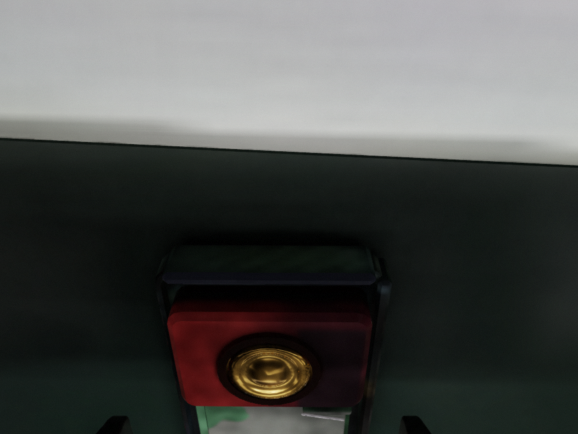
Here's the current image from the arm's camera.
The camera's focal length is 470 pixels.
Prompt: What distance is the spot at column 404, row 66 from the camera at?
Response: 3.6 inches.

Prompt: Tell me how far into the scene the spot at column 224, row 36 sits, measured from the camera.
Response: 3.4 inches.

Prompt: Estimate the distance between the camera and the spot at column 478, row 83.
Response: 3.6 inches.

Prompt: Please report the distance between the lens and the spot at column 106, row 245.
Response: 4.6 inches.

